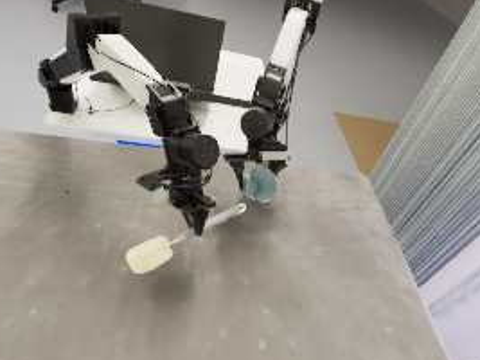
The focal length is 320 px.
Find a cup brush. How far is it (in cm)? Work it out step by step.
Pixel: (155, 252)
Opposite edges: (129, 264), (194, 232)
Span in pixels = sqrt((194 - 129)**2 + (264 - 232)**2) = 72 px
Physical span ~ 13.6 cm
Depth = focal length * physical span / span in pixels = 320 * 13.6 / 72 = 60.4 cm
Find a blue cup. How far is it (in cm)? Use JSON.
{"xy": [256, 188], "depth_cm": 87.8}
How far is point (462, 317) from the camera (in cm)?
148.4
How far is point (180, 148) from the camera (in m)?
0.546
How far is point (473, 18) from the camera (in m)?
1.516
